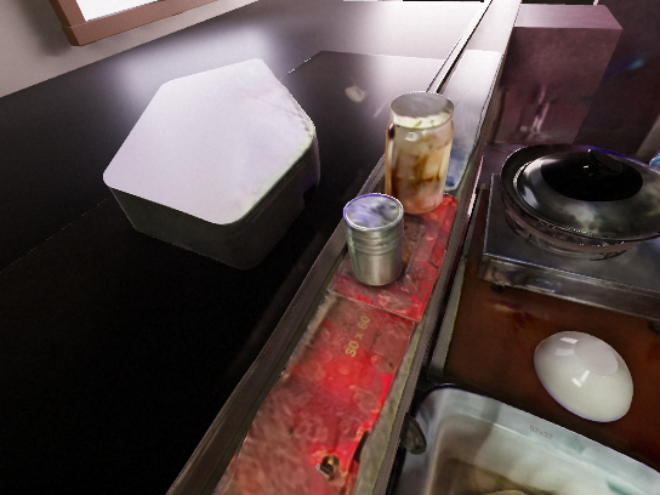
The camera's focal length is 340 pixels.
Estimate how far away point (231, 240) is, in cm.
32.3
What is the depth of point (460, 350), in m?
0.652
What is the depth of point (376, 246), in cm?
29.5
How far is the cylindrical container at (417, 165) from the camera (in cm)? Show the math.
True size ≈ 6.7 cm
Edges: (384, 165), (447, 166)
Size in the image = √((447 − 384)² + (166 − 165)²) = 63 px
Distance = focal length × true size / size in the image = 340 × 6.7 / 63 = 36.2 cm
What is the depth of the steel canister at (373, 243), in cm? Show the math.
True size ≈ 8.6 cm
Edges: (373, 194), (373, 285)
Size in the image = 285 − 194 = 91 px
Distance = focal length × true size / size in the image = 340 × 8.6 / 91 = 32.1 cm
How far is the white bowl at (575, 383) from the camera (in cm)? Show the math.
True size ≈ 12.7 cm
Edges: (558, 402), (612, 348)
Size in the image = √((612 − 558)² + (402 − 348)²) = 76 px
Distance = focal length × true size / size in the image = 340 × 12.7 / 76 = 56.8 cm
